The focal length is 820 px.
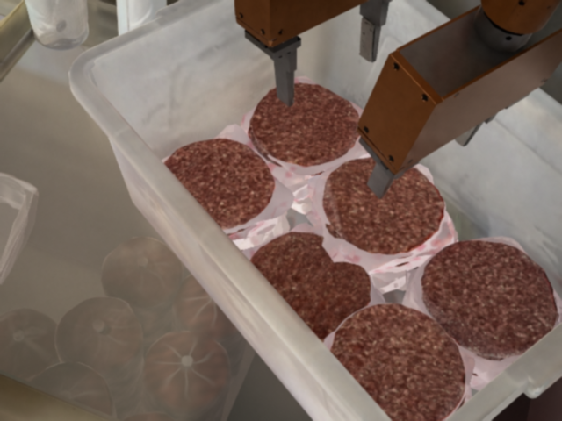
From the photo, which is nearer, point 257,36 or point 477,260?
point 257,36

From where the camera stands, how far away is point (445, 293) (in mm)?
768

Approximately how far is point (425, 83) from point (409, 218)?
0.331 metres

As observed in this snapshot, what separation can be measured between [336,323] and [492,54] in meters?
0.325

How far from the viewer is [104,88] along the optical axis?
30.17 inches

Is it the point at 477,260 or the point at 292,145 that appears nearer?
the point at 477,260

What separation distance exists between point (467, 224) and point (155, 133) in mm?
341

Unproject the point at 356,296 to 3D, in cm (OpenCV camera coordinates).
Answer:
(7.0, 8.0, 77.0)

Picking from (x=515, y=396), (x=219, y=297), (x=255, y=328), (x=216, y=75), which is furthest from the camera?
(x=216, y=75)

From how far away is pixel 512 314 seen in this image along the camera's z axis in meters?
0.758

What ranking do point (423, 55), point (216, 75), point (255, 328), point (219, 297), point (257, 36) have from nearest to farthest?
point (423, 55) < point (257, 36) < point (255, 328) < point (219, 297) < point (216, 75)

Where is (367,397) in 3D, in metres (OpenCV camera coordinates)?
(0.058, 0.126, 0.556)

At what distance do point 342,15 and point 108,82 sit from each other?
0.911ft

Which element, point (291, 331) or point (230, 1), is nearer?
point (291, 331)

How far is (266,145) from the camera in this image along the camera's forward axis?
85.9 cm

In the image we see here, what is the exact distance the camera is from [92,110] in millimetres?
706

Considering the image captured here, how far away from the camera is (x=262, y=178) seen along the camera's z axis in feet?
2.755

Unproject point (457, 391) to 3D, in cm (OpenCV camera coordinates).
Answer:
(14.8, 15.1, 68.8)

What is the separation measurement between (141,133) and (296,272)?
0.699ft

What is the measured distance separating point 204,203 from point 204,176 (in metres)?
0.033

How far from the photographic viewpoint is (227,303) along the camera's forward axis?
75.8cm

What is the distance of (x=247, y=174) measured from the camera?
2.759 feet

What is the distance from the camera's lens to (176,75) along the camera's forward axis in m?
0.816
